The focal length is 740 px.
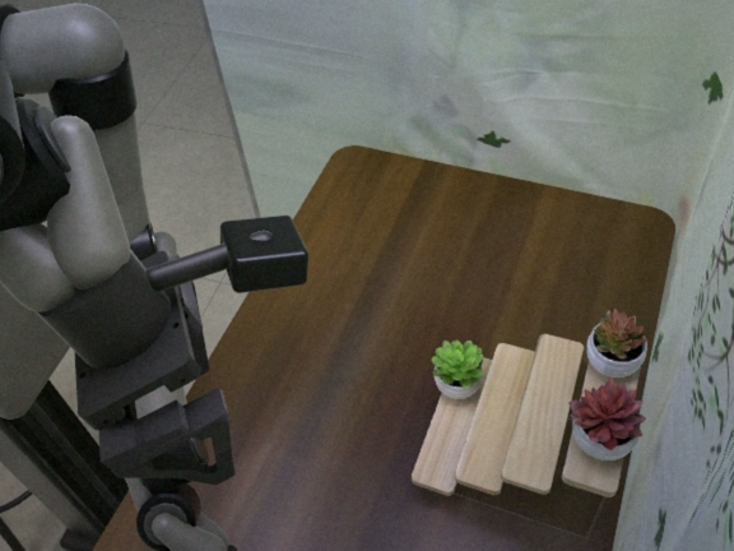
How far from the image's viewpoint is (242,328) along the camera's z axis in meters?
1.139

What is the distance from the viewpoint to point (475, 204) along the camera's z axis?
49.93 inches

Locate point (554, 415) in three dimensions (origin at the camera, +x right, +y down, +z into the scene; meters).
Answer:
(0.213, 0.158, 0.853)

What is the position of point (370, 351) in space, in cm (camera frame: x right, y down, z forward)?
(0.5, 11.2, 109.7)

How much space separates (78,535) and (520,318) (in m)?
0.947

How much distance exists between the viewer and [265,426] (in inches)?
40.55

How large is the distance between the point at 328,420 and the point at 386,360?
0.126m

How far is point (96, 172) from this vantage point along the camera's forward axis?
0.362 metres

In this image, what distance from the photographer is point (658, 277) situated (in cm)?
114.6

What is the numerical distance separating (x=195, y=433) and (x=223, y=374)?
72.2 centimetres

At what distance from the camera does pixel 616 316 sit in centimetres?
80.6

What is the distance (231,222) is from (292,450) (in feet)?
2.134

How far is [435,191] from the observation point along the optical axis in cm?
129.4

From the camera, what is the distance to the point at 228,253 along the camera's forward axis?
0.394m

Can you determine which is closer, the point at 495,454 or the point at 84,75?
the point at 84,75

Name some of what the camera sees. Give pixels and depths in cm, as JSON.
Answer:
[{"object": "pink red succulent", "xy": [612, 426], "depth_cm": 72.8}, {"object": "orange brown succulent", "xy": [622, 350], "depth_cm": 78.7}, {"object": "light green succulent", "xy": [455, 374], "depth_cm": 94.0}]

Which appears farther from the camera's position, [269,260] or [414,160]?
[414,160]

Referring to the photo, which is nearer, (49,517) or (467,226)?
(467,226)
